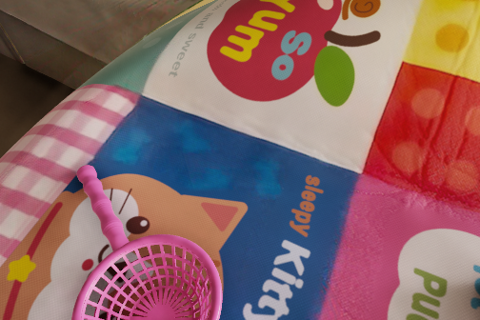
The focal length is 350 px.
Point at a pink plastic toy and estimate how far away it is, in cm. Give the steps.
Location: (121, 245)
Edges: (87, 277), (220, 282)
Span in the image = sqrt((220 - 87)**2 + (282 - 277)**2) = 133 px
Actual span ~ 7.8 cm
Distance from the camera = focal length * actual span / span in the image = 350 * 7.8 / 133 = 20.5 cm
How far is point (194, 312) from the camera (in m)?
0.21
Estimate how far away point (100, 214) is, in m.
0.23
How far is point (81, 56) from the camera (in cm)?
84.5
